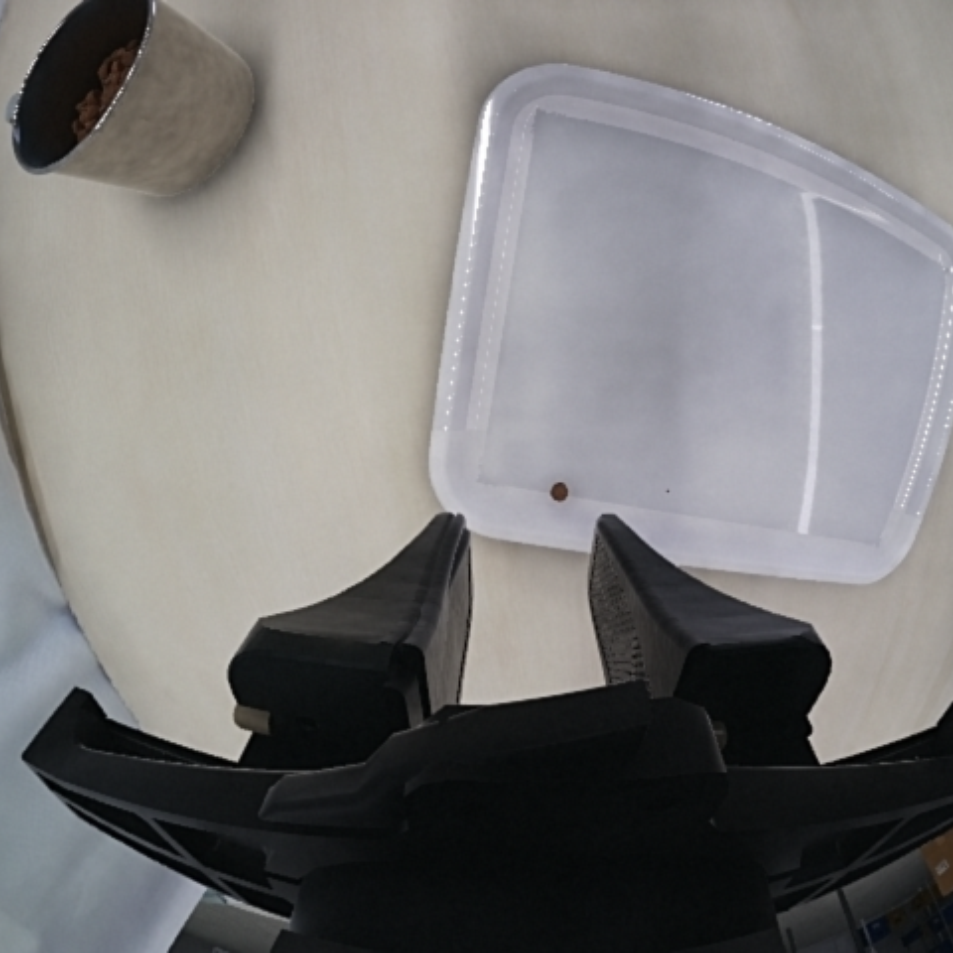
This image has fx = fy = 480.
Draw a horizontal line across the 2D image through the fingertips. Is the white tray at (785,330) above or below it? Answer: In the 2D image, the white tray at (785,330) is above the fingertips.
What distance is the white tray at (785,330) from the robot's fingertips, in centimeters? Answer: About 14.6 cm straight-line.
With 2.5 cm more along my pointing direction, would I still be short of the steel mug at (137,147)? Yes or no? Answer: yes
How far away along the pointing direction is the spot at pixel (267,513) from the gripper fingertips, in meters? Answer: 0.076 m ahead.
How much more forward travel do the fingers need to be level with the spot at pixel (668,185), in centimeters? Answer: 8.3 cm from the fingertips.
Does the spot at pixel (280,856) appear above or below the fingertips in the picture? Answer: The spot at pixel (280,856) appears below the fingertips in the picture.
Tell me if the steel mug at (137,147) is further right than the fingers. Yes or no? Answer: no
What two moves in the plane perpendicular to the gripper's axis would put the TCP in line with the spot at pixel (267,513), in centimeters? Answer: The sideways and vertical offset from the gripper's axis to the spot at pixel (267,513) is 12.1 cm to the left and 3.6 cm down.
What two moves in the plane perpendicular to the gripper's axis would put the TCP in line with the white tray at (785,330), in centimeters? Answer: The sideways and vertical offset from the gripper's axis to the white tray at (785,330) is 11.0 cm to the right and 5.6 cm up.
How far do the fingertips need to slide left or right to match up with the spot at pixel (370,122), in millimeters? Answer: Roughly 64 mm to the left for the spot at pixel (370,122).
